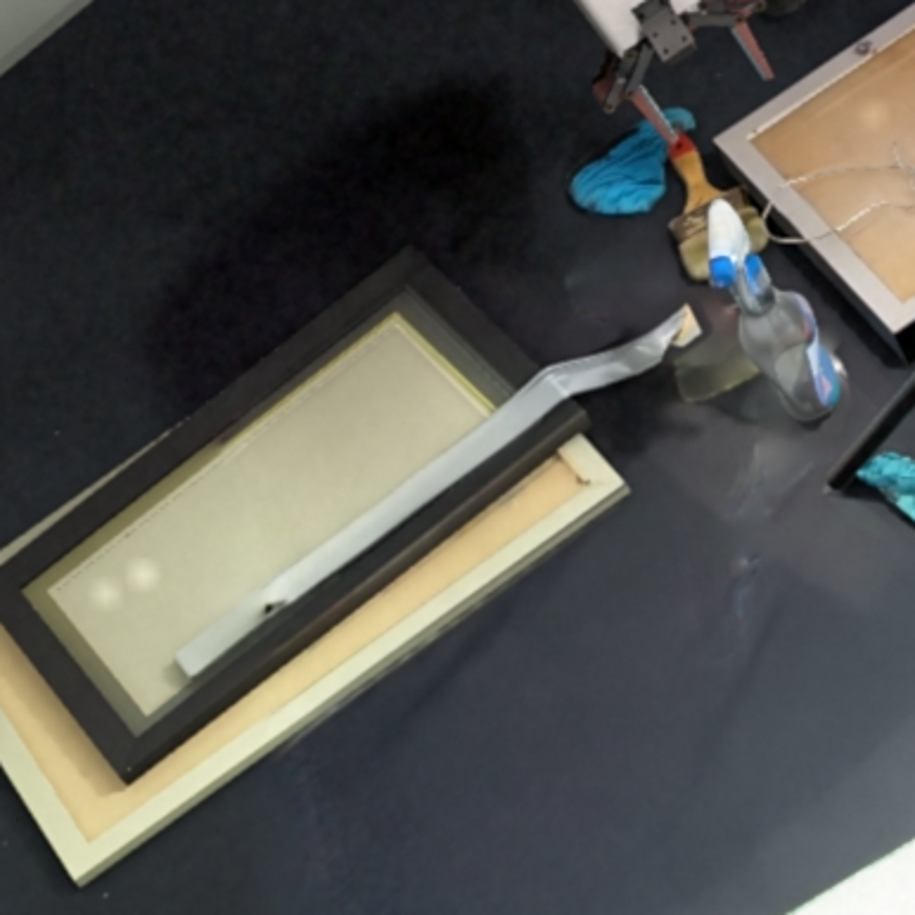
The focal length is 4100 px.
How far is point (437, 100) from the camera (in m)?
3.540
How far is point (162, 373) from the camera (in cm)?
346.4
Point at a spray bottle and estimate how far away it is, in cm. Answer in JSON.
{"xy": [773, 337], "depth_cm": 307.5}
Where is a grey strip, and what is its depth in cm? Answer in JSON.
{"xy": [404, 496], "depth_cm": 321.7}
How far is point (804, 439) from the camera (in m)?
3.116
